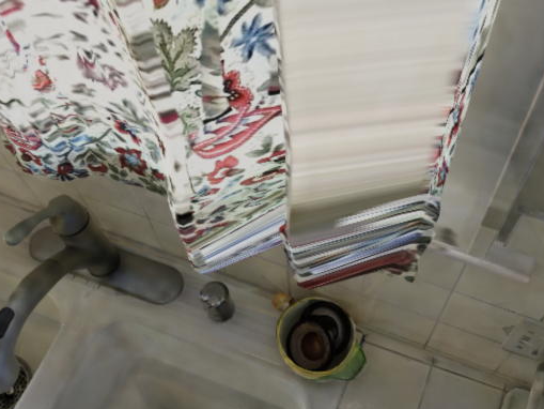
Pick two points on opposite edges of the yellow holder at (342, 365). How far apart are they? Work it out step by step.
Real size ≈ 12.3 cm
Edge pixels: (314, 296), (325, 382)
Size in pixels = √((325 − 314)² + (382 − 296)²) = 87 px
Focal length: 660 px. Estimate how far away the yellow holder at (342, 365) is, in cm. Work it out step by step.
Distance = focal length × real size / size in pixels = 660 × 12.3 / 87 = 93.3 cm
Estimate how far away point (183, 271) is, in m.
1.049
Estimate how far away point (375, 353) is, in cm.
100.4
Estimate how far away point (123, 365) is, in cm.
115.2
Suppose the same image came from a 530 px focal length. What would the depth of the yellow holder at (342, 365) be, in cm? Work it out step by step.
Distance = focal length × real size / size in pixels = 530 × 12.3 / 87 = 74.9 cm
